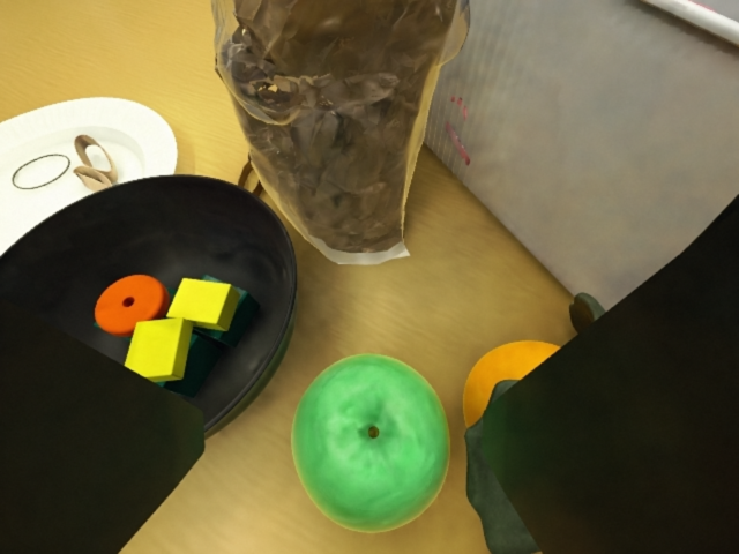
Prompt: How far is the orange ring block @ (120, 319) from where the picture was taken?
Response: 186 millimetres

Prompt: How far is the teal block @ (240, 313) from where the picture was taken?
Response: 206 millimetres

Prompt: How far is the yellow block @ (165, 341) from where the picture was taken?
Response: 171 millimetres

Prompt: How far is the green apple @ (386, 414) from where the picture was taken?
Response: 134 millimetres

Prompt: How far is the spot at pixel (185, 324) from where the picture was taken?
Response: 178 millimetres

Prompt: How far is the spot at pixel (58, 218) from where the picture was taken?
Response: 192 millimetres

